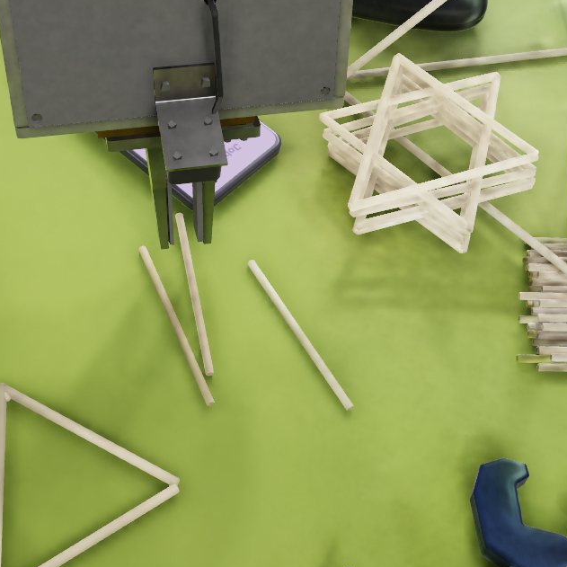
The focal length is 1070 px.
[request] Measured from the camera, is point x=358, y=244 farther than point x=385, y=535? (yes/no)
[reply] Yes
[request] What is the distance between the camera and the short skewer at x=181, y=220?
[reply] 23.0 inches
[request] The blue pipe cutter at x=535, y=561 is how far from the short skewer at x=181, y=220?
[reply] 10.0 inches
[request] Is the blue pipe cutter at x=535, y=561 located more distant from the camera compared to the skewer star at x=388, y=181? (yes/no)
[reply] No
